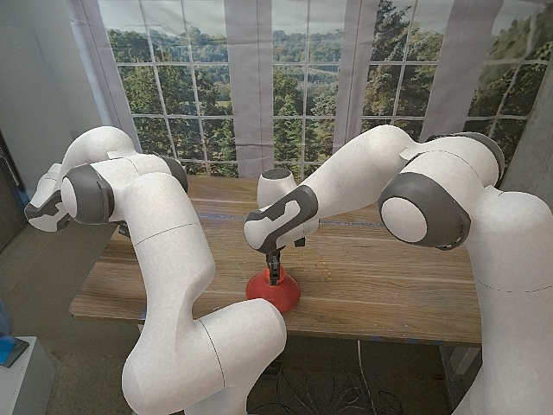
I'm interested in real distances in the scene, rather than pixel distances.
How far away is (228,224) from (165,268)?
826 millimetres

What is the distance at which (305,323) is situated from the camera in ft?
3.471

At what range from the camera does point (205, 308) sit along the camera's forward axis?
3.564ft

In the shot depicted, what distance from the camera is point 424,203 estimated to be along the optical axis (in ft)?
1.541

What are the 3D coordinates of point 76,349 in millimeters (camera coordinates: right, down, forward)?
(-1000, 710, 1912)

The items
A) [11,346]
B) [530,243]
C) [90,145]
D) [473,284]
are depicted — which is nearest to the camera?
[530,243]

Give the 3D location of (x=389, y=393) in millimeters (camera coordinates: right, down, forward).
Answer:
(525, 866, 1780)

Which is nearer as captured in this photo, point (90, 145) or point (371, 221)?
point (90, 145)

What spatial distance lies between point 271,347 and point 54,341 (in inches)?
71.73

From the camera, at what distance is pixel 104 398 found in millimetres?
1729

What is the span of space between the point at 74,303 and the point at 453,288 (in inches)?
44.13

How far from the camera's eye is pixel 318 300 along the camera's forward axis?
3.689 ft

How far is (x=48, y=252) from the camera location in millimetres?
2444

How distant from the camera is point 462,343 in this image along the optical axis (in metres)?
1.037

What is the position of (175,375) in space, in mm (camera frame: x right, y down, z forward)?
(-136, 228, 518)

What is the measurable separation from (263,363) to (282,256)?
685 mm

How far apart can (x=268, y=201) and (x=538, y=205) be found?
0.551 meters

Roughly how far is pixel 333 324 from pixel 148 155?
26.44 inches

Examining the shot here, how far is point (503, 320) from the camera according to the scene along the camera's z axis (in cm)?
51.5

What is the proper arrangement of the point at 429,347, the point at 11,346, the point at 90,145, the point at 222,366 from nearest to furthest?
the point at 222,366
the point at 90,145
the point at 11,346
the point at 429,347

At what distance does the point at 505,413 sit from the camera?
0.512 metres

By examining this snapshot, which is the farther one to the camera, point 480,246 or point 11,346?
point 11,346

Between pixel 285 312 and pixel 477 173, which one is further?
pixel 285 312
